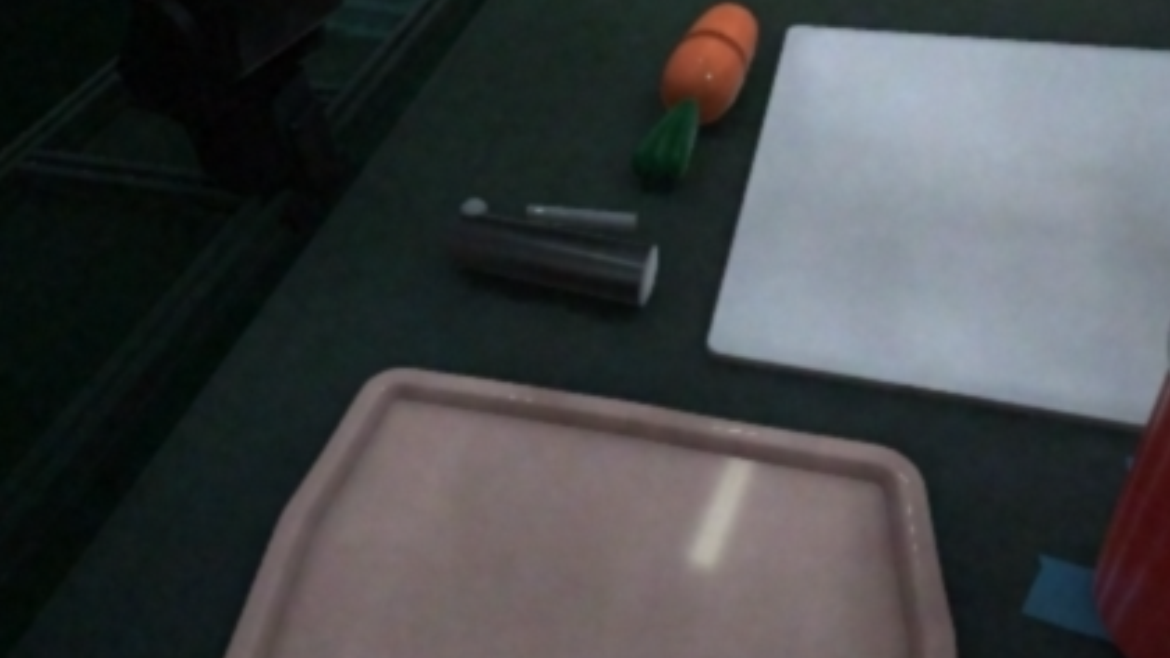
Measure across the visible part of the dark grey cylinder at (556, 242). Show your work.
Real size ≈ 9.3 cm
Opposite edges: (459, 222), (657, 264)
Size in the image = √((657 - 459)² + (264 - 222)²) = 202 px
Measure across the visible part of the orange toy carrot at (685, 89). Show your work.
Real size ≈ 3.8 cm
Opposite edges: (663, 78), (726, 109)
Size in the image = √((726 - 663)² + (109 - 78)²) = 70 px
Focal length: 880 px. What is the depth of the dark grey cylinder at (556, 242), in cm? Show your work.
Distance = focal length · real size / size in the image = 880 · 9.3 / 202 = 40.5 cm
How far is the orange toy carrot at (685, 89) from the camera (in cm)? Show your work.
Distance = focal length · real size / size in the image = 880 · 3.8 / 70 = 47.8 cm
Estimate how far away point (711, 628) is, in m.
0.290
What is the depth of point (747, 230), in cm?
42.0
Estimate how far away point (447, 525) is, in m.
0.326
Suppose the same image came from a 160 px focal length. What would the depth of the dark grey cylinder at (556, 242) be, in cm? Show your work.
Distance = focal length · real size / size in the image = 160 · 9.3 / 202 = 7.4 cm
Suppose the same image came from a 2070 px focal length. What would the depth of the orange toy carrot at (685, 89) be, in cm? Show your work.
Distance = focal length · real size / size in the image = 2070 · 3.8 / 70 = 112.4 cm
